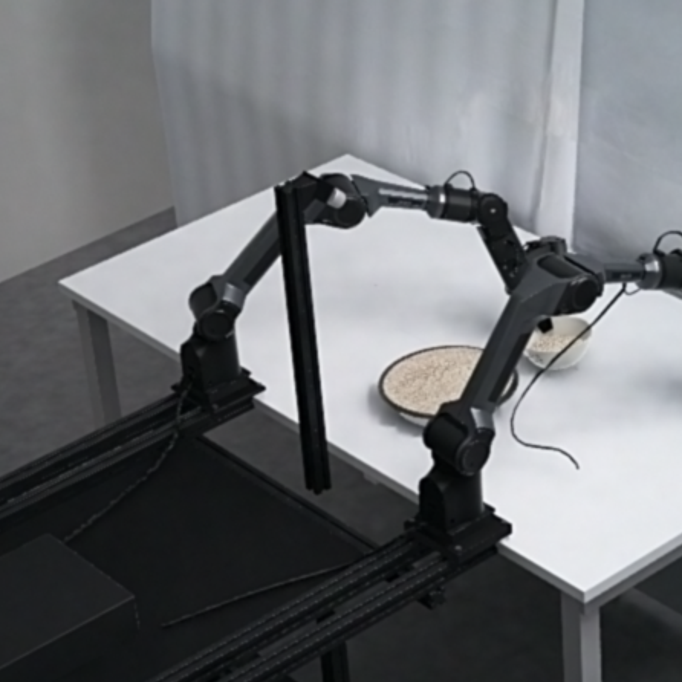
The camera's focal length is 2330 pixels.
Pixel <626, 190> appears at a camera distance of 4.2 m.
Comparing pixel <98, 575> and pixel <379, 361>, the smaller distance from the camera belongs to pixel <98, 575>.
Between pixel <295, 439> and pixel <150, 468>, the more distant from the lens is pixel <295, 439>.
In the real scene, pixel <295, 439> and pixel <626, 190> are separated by 1.3 m, point to point.
